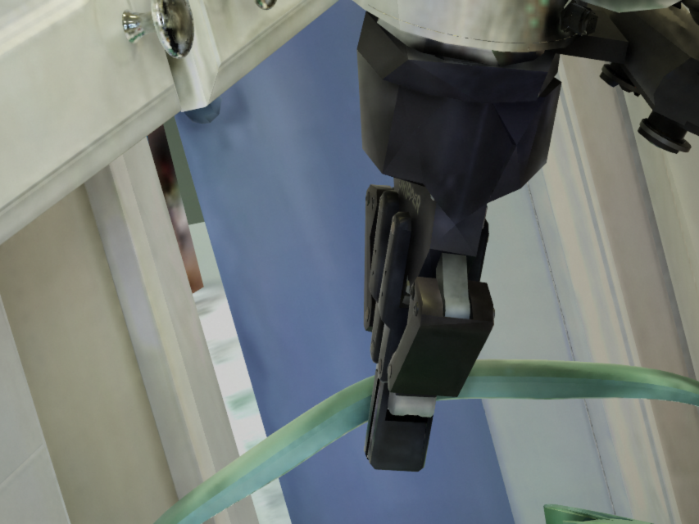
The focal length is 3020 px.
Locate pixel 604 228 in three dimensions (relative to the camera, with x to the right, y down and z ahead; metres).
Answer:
(0.236, -0.031, 2.798)

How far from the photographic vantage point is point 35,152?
1035 mm

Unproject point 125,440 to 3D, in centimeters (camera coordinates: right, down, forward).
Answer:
(-13.4, 10.7, 180.6)

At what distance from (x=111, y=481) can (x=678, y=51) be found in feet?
2.540

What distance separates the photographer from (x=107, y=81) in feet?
3.613

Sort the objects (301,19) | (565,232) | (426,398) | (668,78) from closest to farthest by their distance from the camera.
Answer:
(668,78) → (426,398) → (301,19) → (565,232)

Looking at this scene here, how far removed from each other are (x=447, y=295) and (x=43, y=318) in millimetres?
679

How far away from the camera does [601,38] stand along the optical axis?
1099mm

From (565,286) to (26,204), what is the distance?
1.685m

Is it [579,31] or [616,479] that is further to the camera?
[616,479]

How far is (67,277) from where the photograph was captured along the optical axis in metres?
1.771

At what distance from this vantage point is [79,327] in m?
1.775

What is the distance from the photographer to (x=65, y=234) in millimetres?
1778

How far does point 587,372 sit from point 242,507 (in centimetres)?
75.2

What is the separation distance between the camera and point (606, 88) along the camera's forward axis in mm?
2975

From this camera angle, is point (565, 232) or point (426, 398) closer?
point (426, 398)

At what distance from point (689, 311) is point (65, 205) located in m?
1.352

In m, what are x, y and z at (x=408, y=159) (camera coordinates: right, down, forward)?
(0.021, -0.037, 1.092)

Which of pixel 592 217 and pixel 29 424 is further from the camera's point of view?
pixel 592 217

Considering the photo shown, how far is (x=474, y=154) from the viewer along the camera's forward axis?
1089 millimetres

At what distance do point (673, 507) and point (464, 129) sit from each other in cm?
180.8

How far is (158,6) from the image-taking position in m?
1.108

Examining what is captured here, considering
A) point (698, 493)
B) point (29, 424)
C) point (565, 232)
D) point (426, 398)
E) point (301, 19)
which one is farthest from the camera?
point (698, 493)
